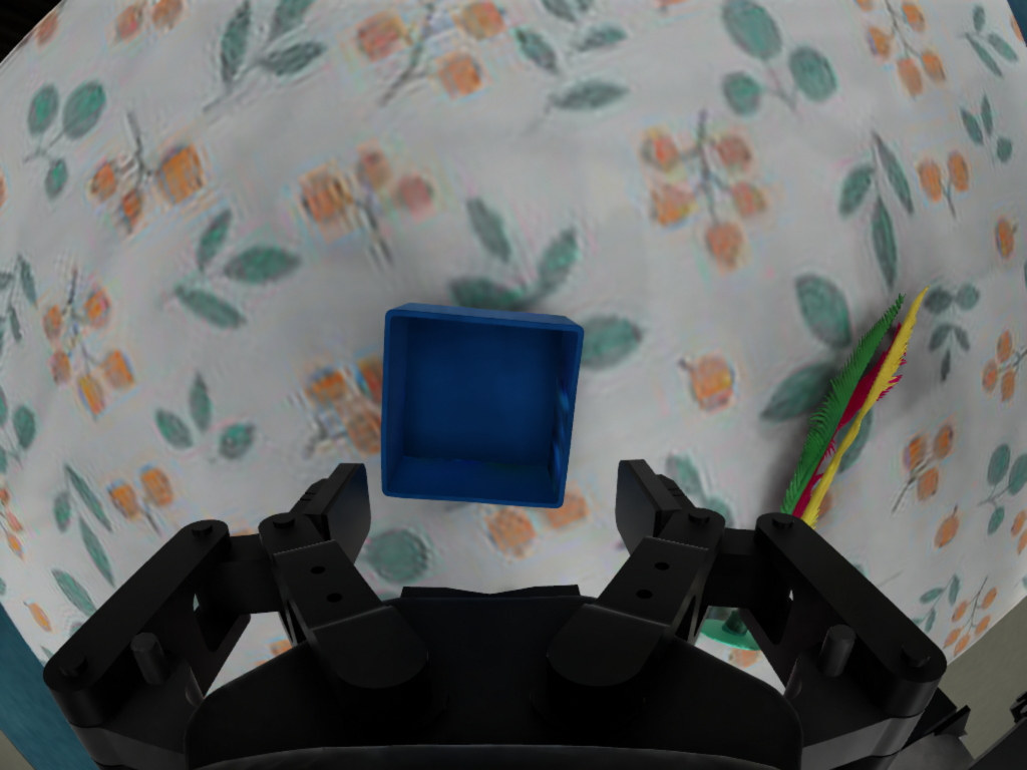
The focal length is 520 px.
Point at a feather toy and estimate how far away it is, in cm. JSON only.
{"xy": [817, 445], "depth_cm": 20.7}
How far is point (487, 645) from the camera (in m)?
0.070
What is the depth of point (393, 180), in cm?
19.7
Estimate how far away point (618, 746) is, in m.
0.050
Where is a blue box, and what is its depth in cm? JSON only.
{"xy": [464, 438], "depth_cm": 20.0}
